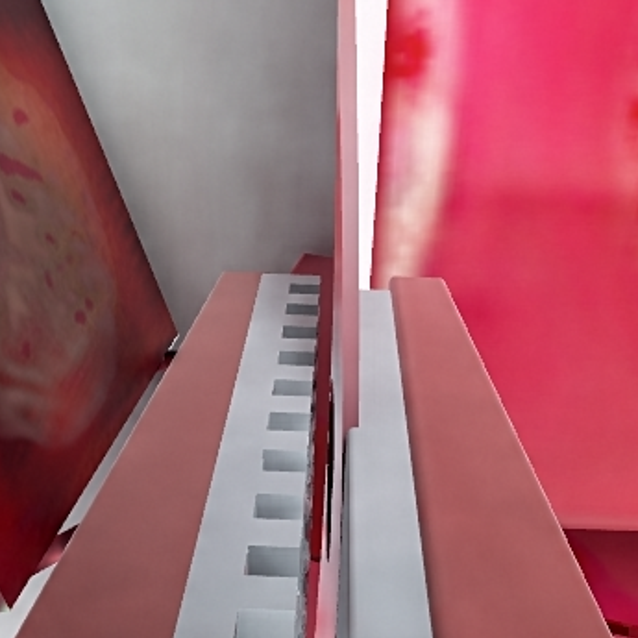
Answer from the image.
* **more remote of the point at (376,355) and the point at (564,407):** The point at (564,407).
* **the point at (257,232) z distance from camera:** 22.2 centimetres.
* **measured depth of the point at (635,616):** 13.9 centimetres.
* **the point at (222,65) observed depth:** 20.4 centimetres.
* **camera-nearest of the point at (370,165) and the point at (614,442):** The point at (370,165).
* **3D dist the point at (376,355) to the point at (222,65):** 15.4 centimetres.
